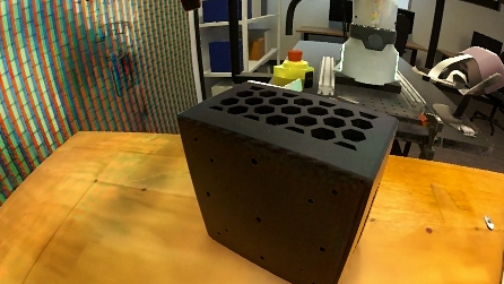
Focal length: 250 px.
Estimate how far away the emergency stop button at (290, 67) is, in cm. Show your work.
Physical span ~ 10.4 cm
Endpoints: (275, 66), (314, 70)
Apparent span = sqrt((314 - 275)**2 + (70 - 66)**2) = 39 px
Depth = focal length * physical span / apparent span = 250 * 10.4 / 39 = 66.7 cm
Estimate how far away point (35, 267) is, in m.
0.181
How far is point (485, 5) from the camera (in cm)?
49.4
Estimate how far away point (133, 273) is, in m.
0.203
